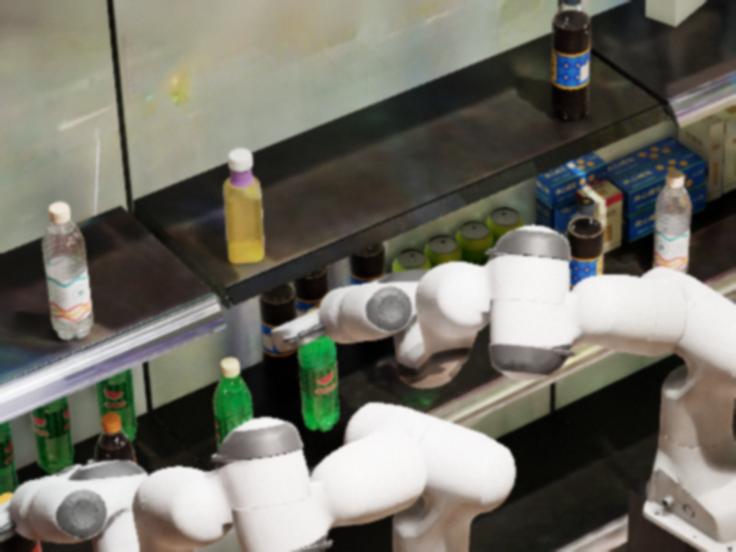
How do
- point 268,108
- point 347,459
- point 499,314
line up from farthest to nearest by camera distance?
point 268,108 → point 499,314 → point 347,459

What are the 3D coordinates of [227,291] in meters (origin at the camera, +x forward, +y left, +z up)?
(4.190, 0.215, -0.023)

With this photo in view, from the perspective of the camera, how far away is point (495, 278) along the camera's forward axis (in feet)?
12.75

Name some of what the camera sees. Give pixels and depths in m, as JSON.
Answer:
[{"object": "tea bottle", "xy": [242, 199], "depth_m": 4.156}, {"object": "water bottle", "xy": [63, 288], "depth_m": 4.024}, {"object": "green bottle", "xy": [324, 403], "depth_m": 4.488}, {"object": "dark brown bottle", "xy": [565, 71], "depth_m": 4.450}]

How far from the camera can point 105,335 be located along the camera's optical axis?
4.10m

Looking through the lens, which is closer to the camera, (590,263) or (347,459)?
(347,459)

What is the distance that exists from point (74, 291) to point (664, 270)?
0.88 metres

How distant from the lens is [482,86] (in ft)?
15.13

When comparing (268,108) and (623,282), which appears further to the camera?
(268,108)

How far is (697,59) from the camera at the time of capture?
183.50 inches

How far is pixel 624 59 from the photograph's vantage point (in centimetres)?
466.7

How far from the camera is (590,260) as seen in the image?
15.494 feet

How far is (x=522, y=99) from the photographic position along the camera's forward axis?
457.7 cm

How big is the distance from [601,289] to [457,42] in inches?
35.22

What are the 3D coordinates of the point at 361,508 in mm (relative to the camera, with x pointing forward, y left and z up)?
(3600, 9, -306)

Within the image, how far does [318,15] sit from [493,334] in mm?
775

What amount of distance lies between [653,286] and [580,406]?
1386mm

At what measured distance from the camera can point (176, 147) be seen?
4.38 meters
